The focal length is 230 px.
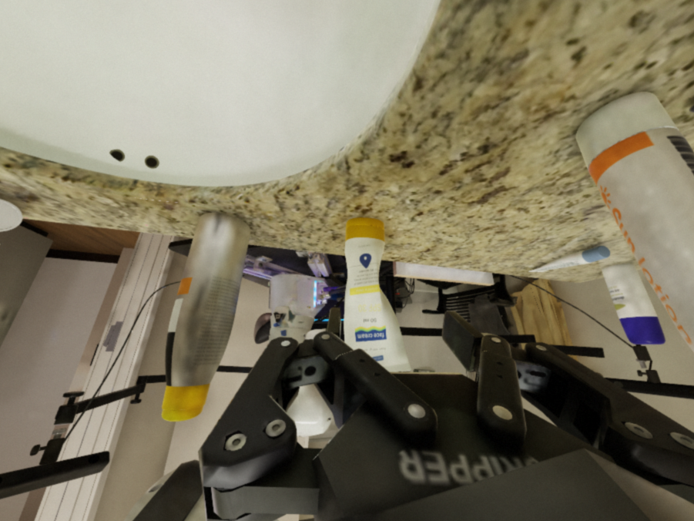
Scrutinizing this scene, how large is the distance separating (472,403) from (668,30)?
18.2 centimetres

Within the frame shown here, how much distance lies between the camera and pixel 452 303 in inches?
70.52

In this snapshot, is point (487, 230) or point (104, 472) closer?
point (487, 230)

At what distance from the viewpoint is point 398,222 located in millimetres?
259

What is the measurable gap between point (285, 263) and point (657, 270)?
681 millimetres

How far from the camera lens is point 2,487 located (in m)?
0.385

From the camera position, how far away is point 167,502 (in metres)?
0.224

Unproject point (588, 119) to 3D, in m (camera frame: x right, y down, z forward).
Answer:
(0.146, -0.084, 0.136)

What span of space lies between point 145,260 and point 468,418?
4.647ft

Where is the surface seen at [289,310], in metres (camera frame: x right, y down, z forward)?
(-0.146, 0.135, 0.597)

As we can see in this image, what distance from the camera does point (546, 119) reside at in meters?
0.140

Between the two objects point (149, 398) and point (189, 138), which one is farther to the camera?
point (149, 398)

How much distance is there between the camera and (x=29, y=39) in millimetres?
201

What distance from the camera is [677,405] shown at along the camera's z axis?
0.944 meters

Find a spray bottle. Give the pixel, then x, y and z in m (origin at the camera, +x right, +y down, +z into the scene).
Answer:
(195, 307), at (-0.137, 0.044, 0.212)

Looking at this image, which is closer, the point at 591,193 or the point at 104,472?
the point at 591,193

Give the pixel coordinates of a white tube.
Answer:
(365, 334)

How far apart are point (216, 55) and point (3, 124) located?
194 millimetres

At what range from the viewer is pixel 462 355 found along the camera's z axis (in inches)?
5.14
